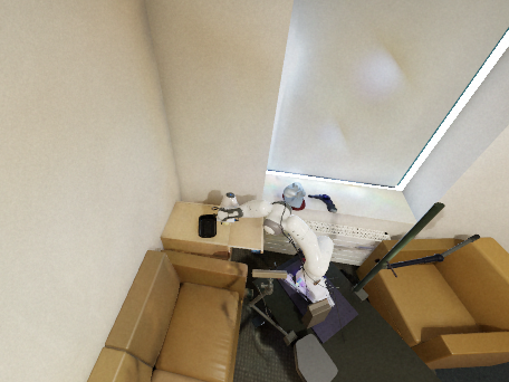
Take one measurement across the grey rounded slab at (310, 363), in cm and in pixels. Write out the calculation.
True size ≈ 18.9 cm
Edge pixels: (297, 373), (327, 353)
Size in pixels = √((327 − 297)² + (373 − 353)²) = 36 px
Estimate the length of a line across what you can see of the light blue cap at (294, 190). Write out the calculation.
True size ≈ 21.5 cm
Edge pixels: (294, 182), (294, 206)
Size in pixels = 206 − 182 = 24 px
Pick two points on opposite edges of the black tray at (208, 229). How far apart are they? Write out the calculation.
True size ≈ 20.5 cm
Edge pixels: (207, 214), (207, 237)
Size in pixels = 237 − 214 = 23 px
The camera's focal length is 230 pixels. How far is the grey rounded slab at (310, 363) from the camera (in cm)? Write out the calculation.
Distance = focal length × true size / size in pixels = 230 × 18.9 / 36 = 120.8 cm
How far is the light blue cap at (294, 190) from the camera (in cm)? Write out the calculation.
Distance = focal length × true size / size in pixels = 230 × 21.5 / 24 = 206.0 cm
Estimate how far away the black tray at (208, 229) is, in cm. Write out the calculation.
Distance = focal length × true size / size in pixels = 230 × 20.5 / 23 = 205.0 cm
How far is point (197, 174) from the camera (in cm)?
208.1
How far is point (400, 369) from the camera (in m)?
1.295
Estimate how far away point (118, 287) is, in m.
1.375
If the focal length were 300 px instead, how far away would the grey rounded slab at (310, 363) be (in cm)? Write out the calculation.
Distance = focal length × true size / size in pixels = 300 × 18.9 / 36 = 157.5 cm
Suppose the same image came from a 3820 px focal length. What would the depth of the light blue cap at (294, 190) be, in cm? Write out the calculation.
Distance = focal length × true size / size in pixels = 3820 × 21.5 / 24 = 3422.1 cm
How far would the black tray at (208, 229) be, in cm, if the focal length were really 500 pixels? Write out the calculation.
Distance = focal length × true size / size in pixels = 500 × 20.5 / 23 = 445.7 cm
